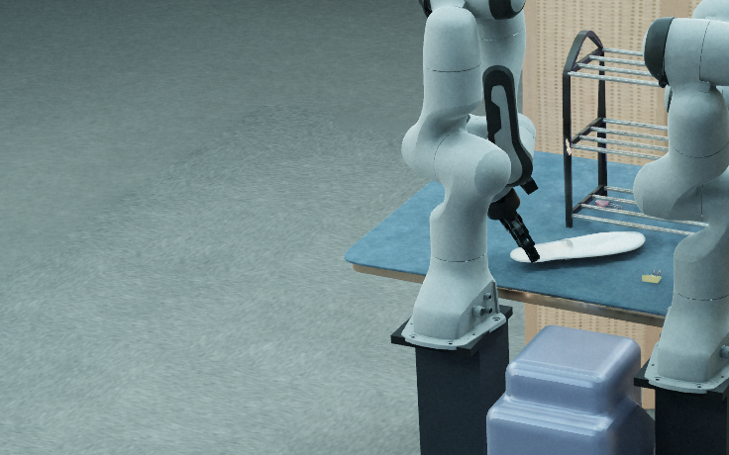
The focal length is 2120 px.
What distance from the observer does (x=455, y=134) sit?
4034mm

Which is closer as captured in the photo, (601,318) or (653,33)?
(653,33)

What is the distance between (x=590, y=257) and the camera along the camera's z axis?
4439 millimetres

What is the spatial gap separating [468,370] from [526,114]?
1.17 meters

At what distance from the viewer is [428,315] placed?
4.08 metres

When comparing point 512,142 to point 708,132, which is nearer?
point 708,132

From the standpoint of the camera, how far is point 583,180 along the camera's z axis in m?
4.84

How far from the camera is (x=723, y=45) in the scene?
3.56 meters

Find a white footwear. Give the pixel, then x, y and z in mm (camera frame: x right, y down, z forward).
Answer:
[598, 246], at (488, 40, 4408)

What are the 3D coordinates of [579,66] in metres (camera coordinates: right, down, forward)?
(0.457, -0.341, 4.486)

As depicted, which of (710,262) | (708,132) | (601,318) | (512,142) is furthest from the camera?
(601,318)

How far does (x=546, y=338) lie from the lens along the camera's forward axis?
4030 mm

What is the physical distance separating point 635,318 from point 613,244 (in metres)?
0.26

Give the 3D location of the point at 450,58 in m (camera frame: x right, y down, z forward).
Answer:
(0.159, -0.314, 3.930)

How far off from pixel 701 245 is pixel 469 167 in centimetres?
45.6

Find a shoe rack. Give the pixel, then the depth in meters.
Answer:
(601, 189), 4.707 meters

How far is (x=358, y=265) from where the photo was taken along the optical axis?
14.754 ft

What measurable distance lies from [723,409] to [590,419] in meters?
0.25

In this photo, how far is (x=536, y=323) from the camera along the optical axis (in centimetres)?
538.2
